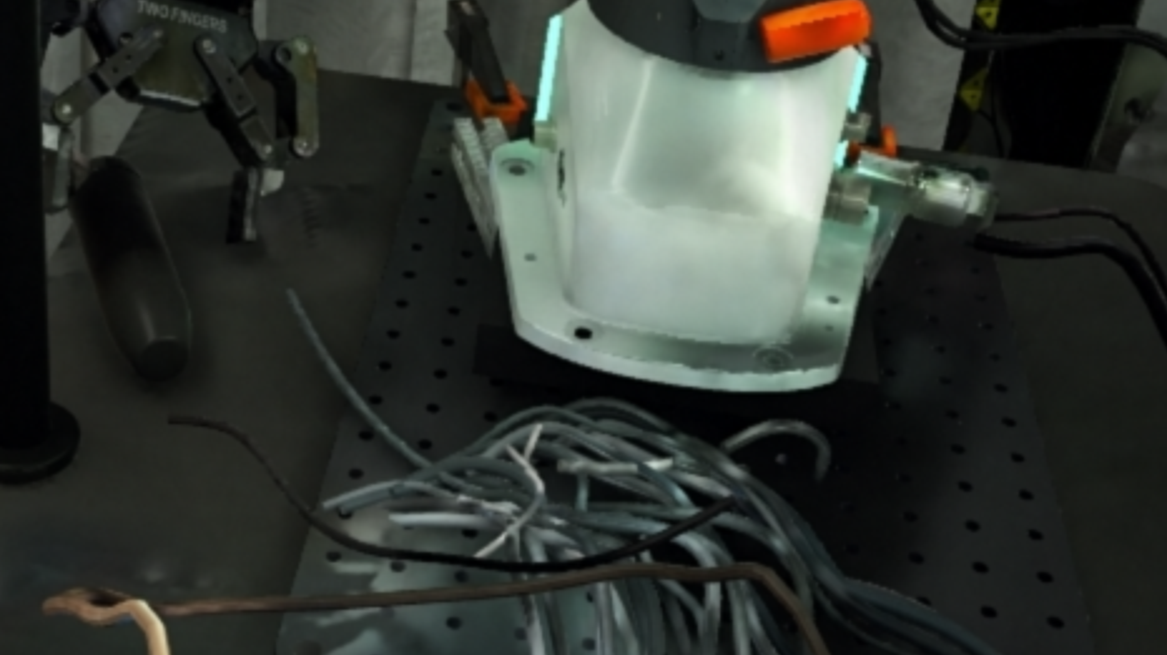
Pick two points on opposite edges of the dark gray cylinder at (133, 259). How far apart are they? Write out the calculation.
True span ≈ 3.8 cm
Opposite edges: (90, 274), (167, 248)
Apparent span = sqrt((167 - 90)^2 + (274 - 248)^2) = 81 px
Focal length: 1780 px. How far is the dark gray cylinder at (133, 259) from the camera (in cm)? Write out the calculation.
Depth = focal length * true span / apparent span = 1780 * 3.8 / 81 = 83.5 cm
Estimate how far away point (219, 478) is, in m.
0.753
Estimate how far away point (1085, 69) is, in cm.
238.6
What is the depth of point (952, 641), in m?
0.646
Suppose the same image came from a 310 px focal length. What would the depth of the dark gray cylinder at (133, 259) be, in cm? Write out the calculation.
Depth = focal length * true span / apparent span = 310 * 3.8 / 81 = 14.5 cm
